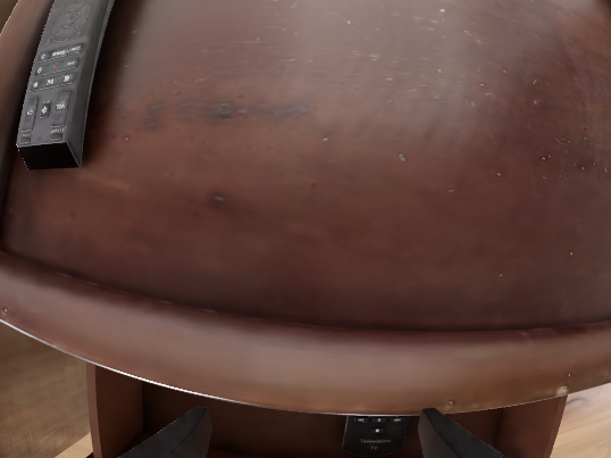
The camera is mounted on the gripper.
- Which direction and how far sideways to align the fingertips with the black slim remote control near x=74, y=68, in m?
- left: 0.129 m
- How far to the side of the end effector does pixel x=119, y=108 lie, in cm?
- left: 10.5 cm
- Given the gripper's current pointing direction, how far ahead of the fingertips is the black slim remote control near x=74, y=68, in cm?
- 5.9 cm
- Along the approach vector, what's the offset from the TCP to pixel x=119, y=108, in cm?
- 7.3 cm
